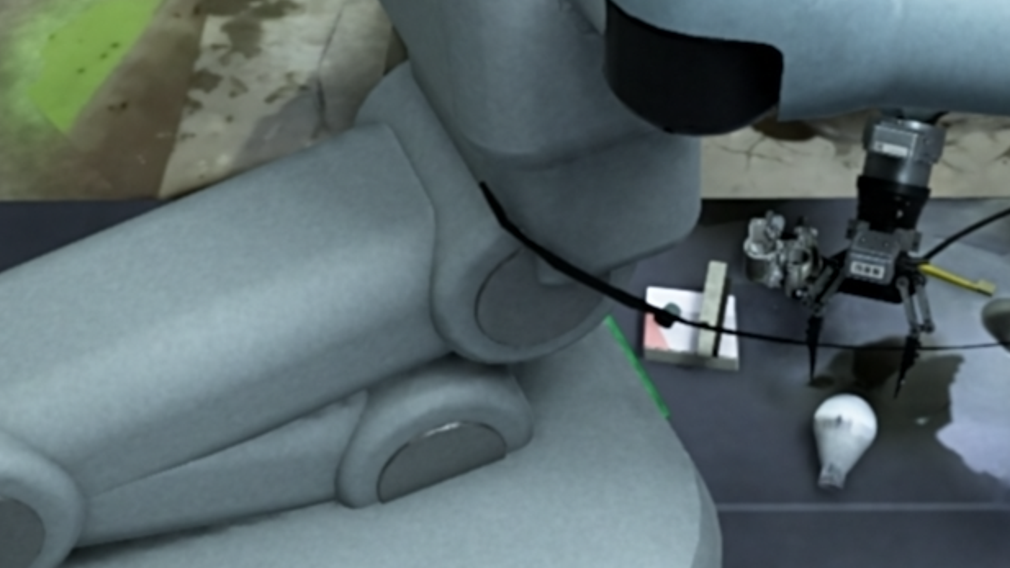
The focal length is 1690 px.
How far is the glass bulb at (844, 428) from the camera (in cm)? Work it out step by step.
Real span ≈ 7.3 cm
Endpoints: (844, 394), (844, 474)
Apparent span = 474 − 394 = 80 px
Depth = focal length × real span / apparent span = 1690 × 7.3 / 80 = 154.2 cm
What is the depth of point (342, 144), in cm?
117.4
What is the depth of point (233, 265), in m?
1.11
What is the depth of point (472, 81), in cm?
94.9
